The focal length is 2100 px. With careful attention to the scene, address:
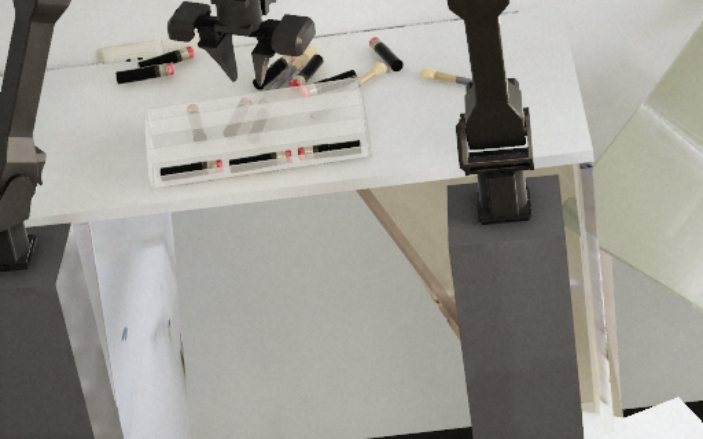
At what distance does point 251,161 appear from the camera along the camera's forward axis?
2.70m

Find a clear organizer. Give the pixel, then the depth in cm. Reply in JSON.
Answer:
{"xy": [278, 129], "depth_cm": 271.4}

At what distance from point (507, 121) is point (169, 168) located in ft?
1.57

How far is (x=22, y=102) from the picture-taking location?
2524 mm

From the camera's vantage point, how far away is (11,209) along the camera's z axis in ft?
8.35

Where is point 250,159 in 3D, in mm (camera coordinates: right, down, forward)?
(-130, -77, 2702)

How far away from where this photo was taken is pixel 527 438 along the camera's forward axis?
2665mm

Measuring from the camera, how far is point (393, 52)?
290.3 cm

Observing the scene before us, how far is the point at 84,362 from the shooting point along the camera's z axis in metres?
2.67

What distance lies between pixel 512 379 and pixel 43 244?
0.61 metres

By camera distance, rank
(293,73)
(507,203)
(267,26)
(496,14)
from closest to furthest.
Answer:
(496,14) → (507,203) → (267,26) → (293,73)

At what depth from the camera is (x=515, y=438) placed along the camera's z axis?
266.5cm

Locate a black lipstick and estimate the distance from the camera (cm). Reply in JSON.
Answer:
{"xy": [137, 74], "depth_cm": 295.5}

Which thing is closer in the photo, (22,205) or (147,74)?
(22,205)

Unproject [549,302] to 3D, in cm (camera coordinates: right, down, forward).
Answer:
(24.1, 10.1, 255.0)

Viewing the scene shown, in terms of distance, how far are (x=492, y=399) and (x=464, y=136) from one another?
0.35 m

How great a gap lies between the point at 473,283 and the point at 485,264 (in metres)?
0.03

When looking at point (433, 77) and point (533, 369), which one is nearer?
point (533, 369)

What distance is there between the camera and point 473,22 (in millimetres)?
2353
